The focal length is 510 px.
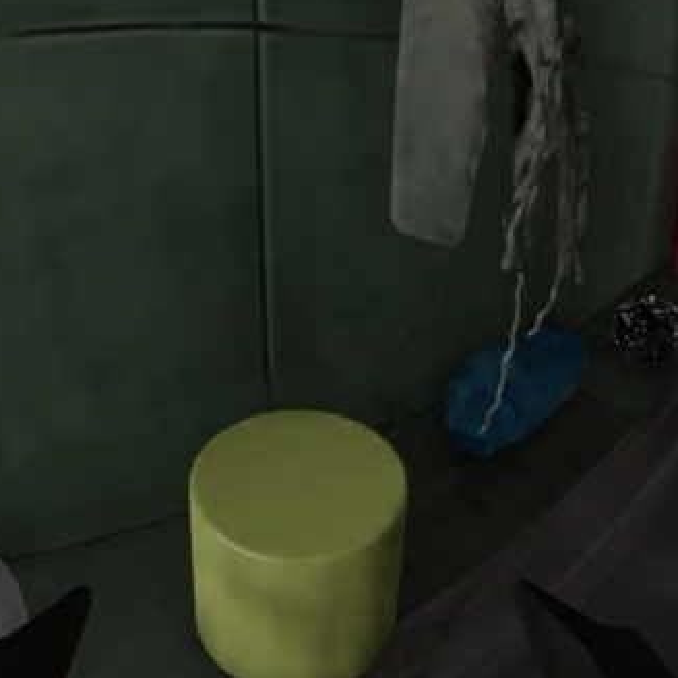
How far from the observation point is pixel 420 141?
0.486 ft

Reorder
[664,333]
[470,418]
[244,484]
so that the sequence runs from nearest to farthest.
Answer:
1. [244,484]
2. [470,418]
3. [664,333]

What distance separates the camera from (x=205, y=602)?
155 mm

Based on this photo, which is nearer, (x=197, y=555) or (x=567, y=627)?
(x=567, y=627)

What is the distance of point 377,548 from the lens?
5.30 inches

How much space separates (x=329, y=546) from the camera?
0.129m

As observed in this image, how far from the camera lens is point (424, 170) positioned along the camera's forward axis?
0.493 ft

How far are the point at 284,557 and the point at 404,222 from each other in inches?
4.13

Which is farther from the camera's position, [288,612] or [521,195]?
[521,195]

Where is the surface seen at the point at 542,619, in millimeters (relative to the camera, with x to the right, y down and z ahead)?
(46, 65, 99)

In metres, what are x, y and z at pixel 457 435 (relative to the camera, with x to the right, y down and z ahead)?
(0.066, 0.055, 0.279)

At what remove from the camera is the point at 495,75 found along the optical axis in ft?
0.459

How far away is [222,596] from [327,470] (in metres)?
0.052

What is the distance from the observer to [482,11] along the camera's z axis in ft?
0.426

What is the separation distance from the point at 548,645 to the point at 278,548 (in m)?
0.071

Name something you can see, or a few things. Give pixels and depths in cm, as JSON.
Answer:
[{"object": "yellow-green cup", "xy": [331, 592], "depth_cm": 13.3}]

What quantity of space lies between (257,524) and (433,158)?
0.392 ft

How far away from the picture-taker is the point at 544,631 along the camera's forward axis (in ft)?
0.317
